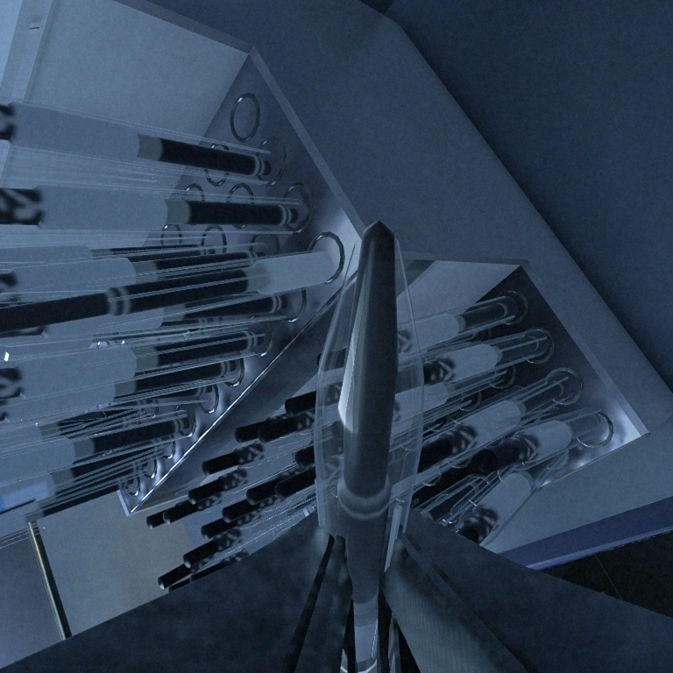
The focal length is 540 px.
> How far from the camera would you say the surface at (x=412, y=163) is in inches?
8 in
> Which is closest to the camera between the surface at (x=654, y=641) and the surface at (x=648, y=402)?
The surface at (x=654, y=641)
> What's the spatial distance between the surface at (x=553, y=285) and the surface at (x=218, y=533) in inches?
6 in
